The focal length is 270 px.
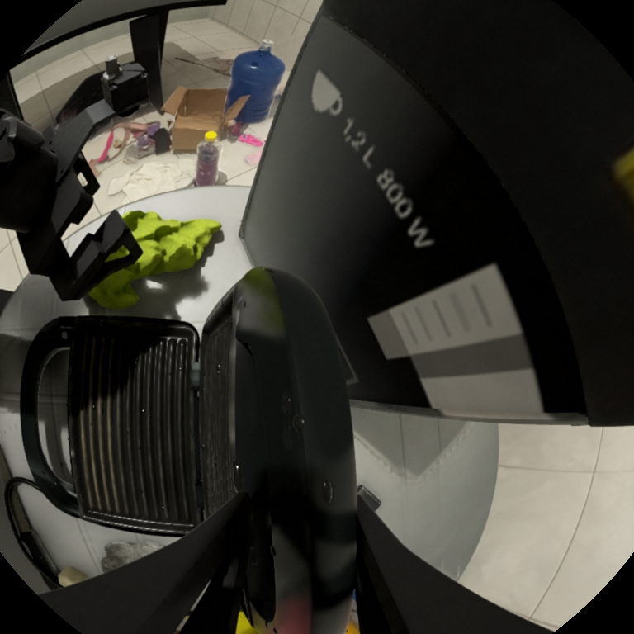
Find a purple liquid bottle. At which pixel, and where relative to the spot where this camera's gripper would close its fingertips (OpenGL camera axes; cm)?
(206,151), offset (-42.0, 70.3, -78.2)

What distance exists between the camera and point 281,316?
7.7cm

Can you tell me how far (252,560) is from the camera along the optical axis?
0.094m

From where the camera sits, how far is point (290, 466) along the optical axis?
62 mm

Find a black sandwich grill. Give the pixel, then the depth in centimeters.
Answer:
[139, 442], 19.6 centimeters

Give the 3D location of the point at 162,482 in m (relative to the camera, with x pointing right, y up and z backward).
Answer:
(-0.145, -0.156, -0.194)

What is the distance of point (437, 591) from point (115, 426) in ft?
0.898

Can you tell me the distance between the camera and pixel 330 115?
11.6cm

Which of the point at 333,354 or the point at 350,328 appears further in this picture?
the point at 350,328

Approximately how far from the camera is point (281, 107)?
5.69 inches

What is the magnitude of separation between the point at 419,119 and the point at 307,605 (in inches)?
6.49

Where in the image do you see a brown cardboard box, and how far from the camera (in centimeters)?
(205,108), 109.6 centimeters

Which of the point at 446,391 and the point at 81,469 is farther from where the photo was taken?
the point at 81,469

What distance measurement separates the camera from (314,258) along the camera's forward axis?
0.193m

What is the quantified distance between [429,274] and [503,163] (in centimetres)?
5.9

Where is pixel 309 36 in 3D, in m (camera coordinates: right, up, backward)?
(-0.004, 0.154, -0.092)

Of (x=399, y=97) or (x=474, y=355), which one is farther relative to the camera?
(x=474, y=355)

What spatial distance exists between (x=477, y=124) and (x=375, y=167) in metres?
0.055

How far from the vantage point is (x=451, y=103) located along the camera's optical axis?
0.065 meters

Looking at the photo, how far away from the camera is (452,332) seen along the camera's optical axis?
0.368ft
